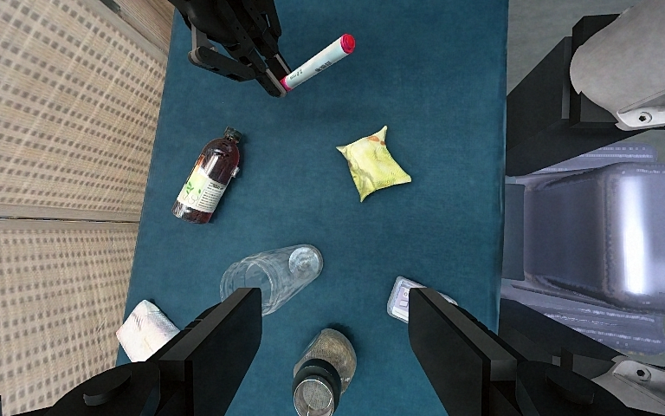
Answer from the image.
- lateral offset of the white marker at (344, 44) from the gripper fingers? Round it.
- 0.01 meters to the right
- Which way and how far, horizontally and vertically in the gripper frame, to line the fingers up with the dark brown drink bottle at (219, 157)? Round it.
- 0.21 meters to the left, 0.12 meters up
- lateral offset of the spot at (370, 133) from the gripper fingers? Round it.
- 0.07 meters to the right
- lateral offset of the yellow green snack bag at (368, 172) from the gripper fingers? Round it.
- 0.06 meters to the right
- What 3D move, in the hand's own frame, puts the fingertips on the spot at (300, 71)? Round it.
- 0.04 meters to the left, 0.19 meters up, 0.18 meters forward
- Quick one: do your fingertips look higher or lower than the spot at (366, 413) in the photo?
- higher
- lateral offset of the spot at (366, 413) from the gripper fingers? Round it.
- 0.05 meters to the right
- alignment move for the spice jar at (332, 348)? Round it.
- 0.00 meters to the left, 0.17 meters down
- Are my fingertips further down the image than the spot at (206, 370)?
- no
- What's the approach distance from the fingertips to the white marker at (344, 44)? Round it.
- roughly 0.13 meters
